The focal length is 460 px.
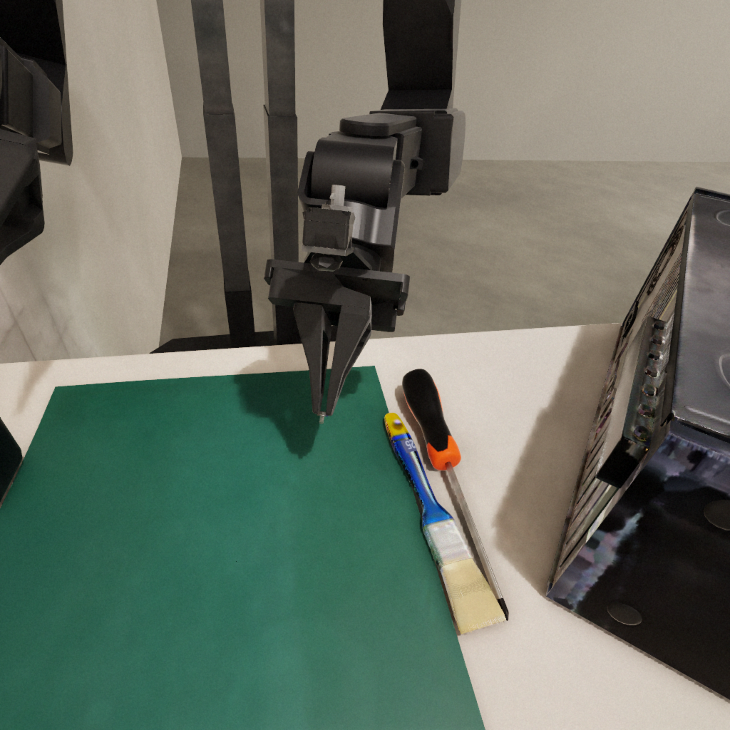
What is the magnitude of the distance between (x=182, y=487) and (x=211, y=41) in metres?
0.608

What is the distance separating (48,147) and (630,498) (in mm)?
682

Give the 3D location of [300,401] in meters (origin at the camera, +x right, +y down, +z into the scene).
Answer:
(-0.062, 0.034, 0.442)

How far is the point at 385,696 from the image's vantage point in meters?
0.266

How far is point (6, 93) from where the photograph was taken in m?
0.398

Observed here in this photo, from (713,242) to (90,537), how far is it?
534 mm

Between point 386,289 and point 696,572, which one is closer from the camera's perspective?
point 696,572

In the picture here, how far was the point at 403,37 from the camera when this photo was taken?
564mm

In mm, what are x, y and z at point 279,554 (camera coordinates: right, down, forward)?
(-60, 133, 325)

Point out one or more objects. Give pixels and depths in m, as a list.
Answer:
- blue handled paint brush [471,597]: 0.305 m

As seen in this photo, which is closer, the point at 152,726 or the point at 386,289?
the point at 152,726

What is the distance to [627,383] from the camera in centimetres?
29.3

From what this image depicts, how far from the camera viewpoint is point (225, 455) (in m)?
0.386

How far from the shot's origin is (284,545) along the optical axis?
0.330 meters

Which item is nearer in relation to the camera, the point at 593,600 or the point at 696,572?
the point at 696,572

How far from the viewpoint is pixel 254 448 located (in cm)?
39.4

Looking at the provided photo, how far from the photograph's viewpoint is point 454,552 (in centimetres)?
32.7

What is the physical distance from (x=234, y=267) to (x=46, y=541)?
2.017ft
